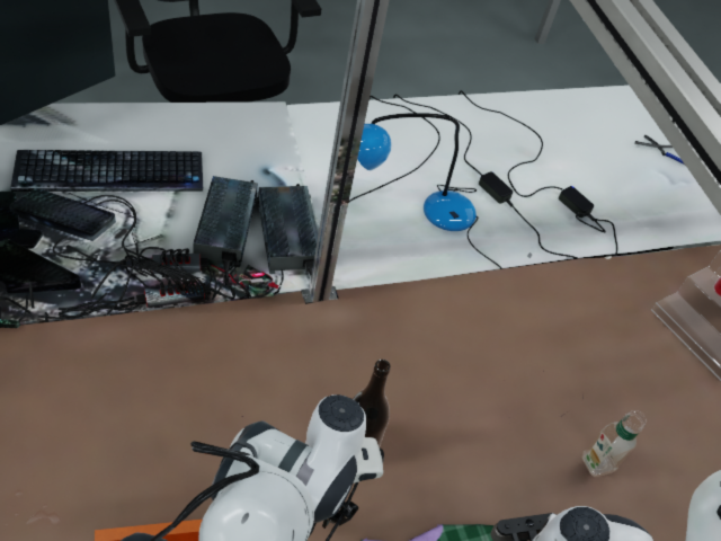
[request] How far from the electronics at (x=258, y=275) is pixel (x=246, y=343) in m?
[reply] 0.18 meters
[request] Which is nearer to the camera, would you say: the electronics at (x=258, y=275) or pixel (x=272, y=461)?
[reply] Pixel (x=272, y=461)
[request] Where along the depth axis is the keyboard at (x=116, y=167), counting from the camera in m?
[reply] 2.03 meters
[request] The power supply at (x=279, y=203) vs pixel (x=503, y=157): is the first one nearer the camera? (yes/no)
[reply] Yes
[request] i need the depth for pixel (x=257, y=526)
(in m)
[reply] 0.82 meters
